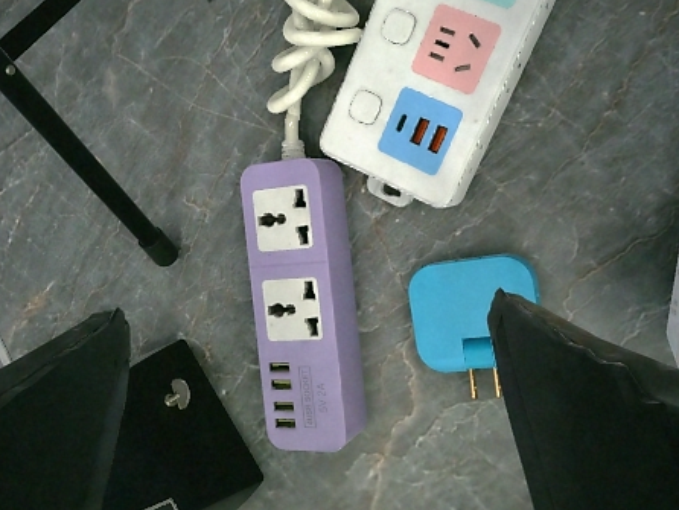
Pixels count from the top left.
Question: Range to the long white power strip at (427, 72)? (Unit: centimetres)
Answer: 31.5

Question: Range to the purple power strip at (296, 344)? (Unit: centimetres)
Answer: 35.7

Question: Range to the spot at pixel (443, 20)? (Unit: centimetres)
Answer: 31.0

